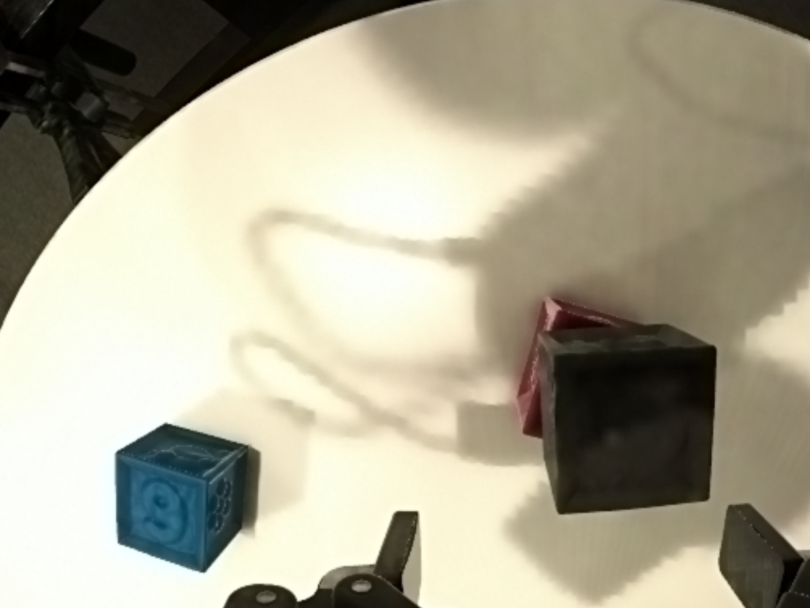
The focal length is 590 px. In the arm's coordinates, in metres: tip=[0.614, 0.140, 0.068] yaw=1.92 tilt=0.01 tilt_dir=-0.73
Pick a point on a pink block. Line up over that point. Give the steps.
Pink block: pixel (531, 418)
Spot straight below the gripper: (563, 490)
Gap right in the image ≈ -0.006 m
Gap up in the image ≈ 0.009 m
Image right, in the arm's axes = (cos(yaw), sin(yaw)) = (cos(1.92), sin(1.92)) = (-0.342, 0.940)
Image up, in the arm's axes = (-sin(yaw), cos(yaw)) = (-0.940, -0.342)
Move = gap right * image right + gap up * image up = -0.006 * (-0.342, 0.940) + 0.009 * (-0.940, -0.342) = (-0.006, -0.009) m
Target = tip + move = (0.614, 0.140) + (-0.006, -0.009) = (0.608, 0.131) m
Distance to move = sqrt((-0.006)^2 + (-0.009)^2) = 0.011 m
Already lined up (within 0.02 m)? 0.011 < 0.02, so yes
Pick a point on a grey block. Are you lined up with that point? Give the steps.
Grey block: pixel (609, 426)
Spot straight below the gripper: (563, 490)
Gap right in the image ≈ 0.015 m
Gap up in the image ≈ 0.021 m
Image right, in the arm's axes = (cos(yaw), sin(yaw)) = (cos(1.92), sin(1.92)) = (-0.342, 0.940)
Image up, in the arm's axes = (-sin(yaw), cos(yaw)) = (-0.940, -0.342)
Move = gap right * image right + gap up * image up = 0.015 * (-0.342, 0.940) + 0.021 * (-0.940, -0.342) = (-0.025, 0.007) m
Target = tip + move = (0.614, 0.140) + (-0.025, 0.007) = (0.589, 0.147) m
Distance to move = sqrt((-0.025)^2 + 0.007^2) = 0.026 m
Lined up (within 0.02 m)? 0.026 >= 0.02, so no
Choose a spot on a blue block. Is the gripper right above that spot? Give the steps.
Blue block: pixel (157, 512)
Spot straight below the gripper: (563, 490)
Gap right in the image ≈ -0.188 m
Gap up in the image ≈ -0.045 m
Image right, in the arm's axes = (cos(yaw), sin(yaw)) = (cos(1.92), sin(1.92)) = (-0.342, 0.940)
Image up, in the arm's axes = (-sin(yaw), cos(yaw)) = (-0.940, -0.342)
Move = gap right * image right + gap up * image up = -0.188 * (-0.342, 0.940) + (-0.045) * (-0.940, -0.342) = (0.107, -0.161) m
Target = tip + move = (0.614, 0.140) + (0.107, -0.161) = (0.721, -0.021) m
Distance to move = sqrt(0.107^2 + (-0.161)^2) = 0.193 m
Lined up (within 0.02 m)? 0.193 >= 0.02, so no
